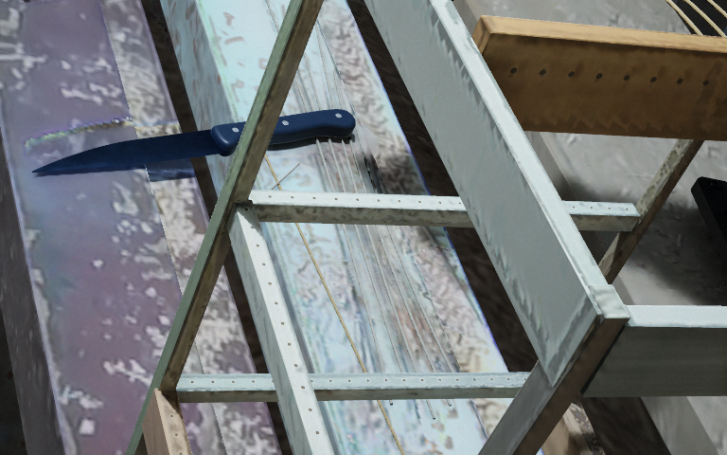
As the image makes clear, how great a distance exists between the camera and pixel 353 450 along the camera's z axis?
2.599 feet

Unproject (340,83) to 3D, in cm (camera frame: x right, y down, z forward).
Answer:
(-1.7, -10.2, 105.1)

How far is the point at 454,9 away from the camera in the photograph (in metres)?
0.44

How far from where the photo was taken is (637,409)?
166.3cm

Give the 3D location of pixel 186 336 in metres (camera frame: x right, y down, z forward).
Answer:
(-0.077, 0.048, 0.645)

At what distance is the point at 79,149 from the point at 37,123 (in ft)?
0.10

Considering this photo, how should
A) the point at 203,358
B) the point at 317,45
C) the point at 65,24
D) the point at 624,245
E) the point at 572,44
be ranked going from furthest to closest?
1. the point at 317,45
2. the point at 65,24
3. the point at 203,358
4. the point at 624,245
5. the point at 572,44

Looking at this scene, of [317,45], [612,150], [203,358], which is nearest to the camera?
[203,358]

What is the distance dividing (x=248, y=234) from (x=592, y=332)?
0.24 m

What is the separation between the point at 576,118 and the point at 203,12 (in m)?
0.63

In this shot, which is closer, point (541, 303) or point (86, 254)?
point (541, 303)

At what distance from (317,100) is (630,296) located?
10.07 inches

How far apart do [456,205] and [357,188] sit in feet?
1.06

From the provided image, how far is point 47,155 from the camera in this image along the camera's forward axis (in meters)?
0.87

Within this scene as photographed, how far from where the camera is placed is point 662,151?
1.18 meters

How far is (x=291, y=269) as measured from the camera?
0.88 metres

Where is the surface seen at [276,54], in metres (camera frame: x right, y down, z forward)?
(-0.032, -0.065, 0.553)

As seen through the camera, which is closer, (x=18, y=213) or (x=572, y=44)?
(x=572, y=44)

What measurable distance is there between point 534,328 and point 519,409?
23mm

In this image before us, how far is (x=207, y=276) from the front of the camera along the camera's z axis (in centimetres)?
62.1

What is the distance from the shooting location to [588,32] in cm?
44.4

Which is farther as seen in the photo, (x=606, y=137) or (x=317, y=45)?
(x=606, y=137)

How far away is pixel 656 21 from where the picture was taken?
1354 millimetres
